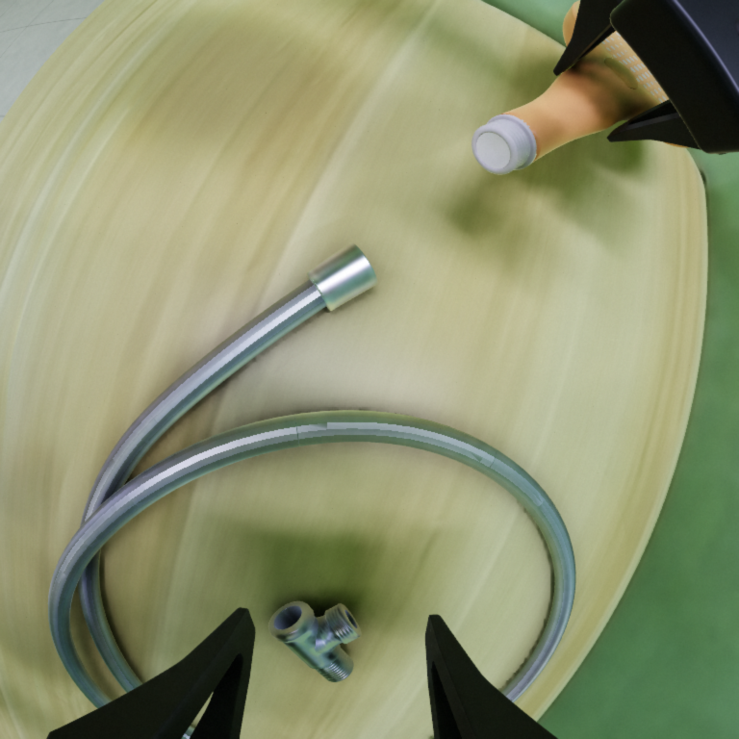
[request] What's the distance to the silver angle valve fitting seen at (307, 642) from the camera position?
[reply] 14.9 cm or so.
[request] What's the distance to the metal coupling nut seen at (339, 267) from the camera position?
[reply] 15.3 cm or so.
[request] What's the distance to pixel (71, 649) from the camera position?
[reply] 12.4 cm or so.
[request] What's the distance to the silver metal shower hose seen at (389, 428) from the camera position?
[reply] 16.4 cm or so.
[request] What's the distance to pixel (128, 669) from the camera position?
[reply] 14.4 cm or so.
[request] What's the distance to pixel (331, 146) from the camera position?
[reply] 17.6 cm or so.
